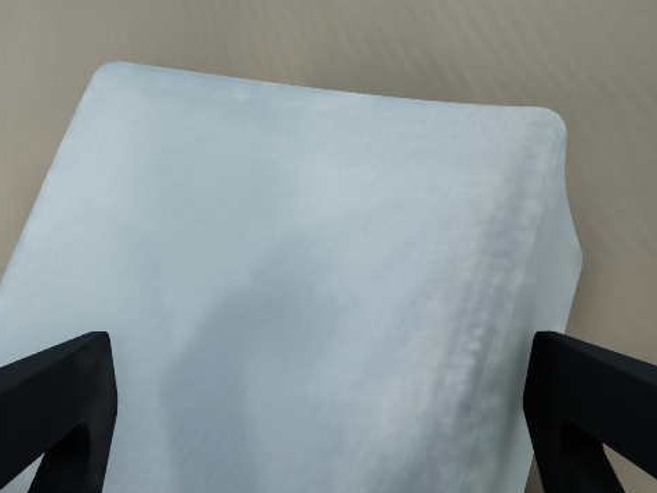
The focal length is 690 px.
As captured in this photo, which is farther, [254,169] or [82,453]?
[254,169]

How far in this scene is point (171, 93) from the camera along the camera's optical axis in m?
0.135

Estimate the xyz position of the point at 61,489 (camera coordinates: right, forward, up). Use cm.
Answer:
(-3.5, 8.8, -3.2)

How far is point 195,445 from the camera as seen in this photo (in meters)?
0.107

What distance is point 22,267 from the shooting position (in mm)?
134

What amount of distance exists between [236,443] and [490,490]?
1.50 inches

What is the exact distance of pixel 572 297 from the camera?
0.472ft

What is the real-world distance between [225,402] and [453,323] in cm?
3.9

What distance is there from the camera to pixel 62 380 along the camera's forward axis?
82 mm

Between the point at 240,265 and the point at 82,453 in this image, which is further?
the point at 240,265

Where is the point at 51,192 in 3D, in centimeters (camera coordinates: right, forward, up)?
(-5.6, 13.8, 1.1)

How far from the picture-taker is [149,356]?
0.385ft

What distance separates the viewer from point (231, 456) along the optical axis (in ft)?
0.339

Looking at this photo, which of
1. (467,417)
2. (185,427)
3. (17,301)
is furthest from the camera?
(17,301)

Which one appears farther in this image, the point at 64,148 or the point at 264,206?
the point at 64,148

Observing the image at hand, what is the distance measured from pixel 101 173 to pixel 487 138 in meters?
0.075

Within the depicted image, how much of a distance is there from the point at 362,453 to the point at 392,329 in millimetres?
18

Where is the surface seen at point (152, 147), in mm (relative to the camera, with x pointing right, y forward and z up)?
(-34, 133, 19)

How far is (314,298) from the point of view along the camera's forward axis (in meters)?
0.108

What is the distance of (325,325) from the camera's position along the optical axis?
105 millimetres

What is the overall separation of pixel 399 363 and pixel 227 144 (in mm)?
55

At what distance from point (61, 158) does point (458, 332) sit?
92 millimetres

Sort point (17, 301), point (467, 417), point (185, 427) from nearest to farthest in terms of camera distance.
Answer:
point (467, 417) < point (185, 427) < point (17, 301)
